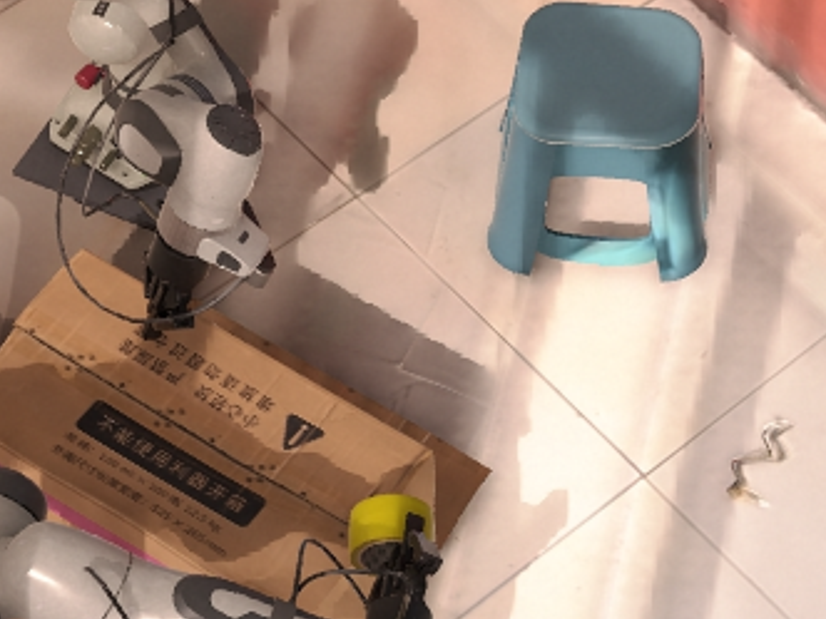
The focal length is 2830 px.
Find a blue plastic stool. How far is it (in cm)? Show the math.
Pixel: (620, 108)
Edge pixels: (596, 263), (611, 4)
Span in pixels = sqrt((611 - 596)**2 + (263 - 4)**2) = 259 px
True span ~ 35.5 cm
Distance from the camera = focal length * true span / span in pixels = 2830 * 35.5 / 259 = 387.9 cm
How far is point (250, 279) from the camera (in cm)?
336.9
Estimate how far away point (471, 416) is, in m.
3.764
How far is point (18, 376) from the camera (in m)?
3.430
